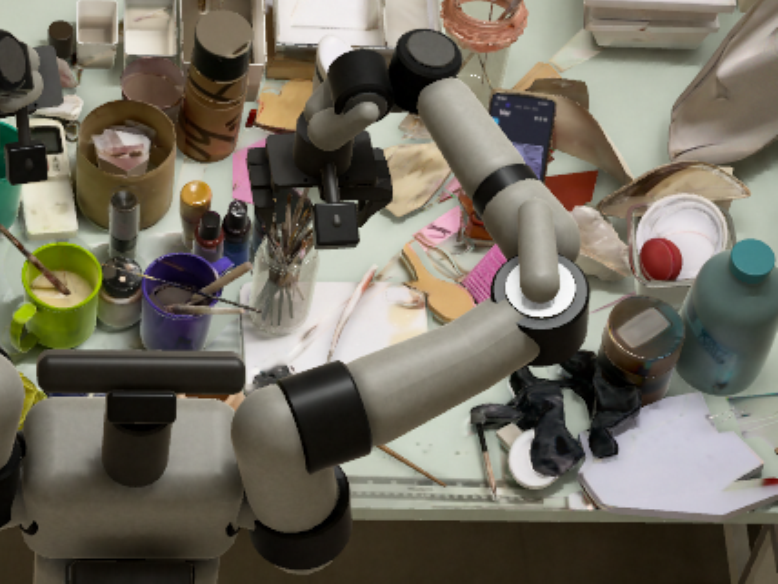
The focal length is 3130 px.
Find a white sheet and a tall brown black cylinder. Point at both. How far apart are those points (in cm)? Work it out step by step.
White sheet: pixel (653, 457), depth ≈ 341.6 cm
Tall brown black cylinder: pixel (209, 80), depth ≈ 349.6 cm
Difference across the image ≈ 63.7 cm
Depth difference = 349.6 - 341.6 = 8.0 cm
Total distance = √(difference across the image² + depth difference²) = √(63.7² + 8.0²) = 64.2 cm
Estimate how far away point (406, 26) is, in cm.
371.4
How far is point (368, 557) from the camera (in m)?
4.243
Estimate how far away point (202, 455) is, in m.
2.801
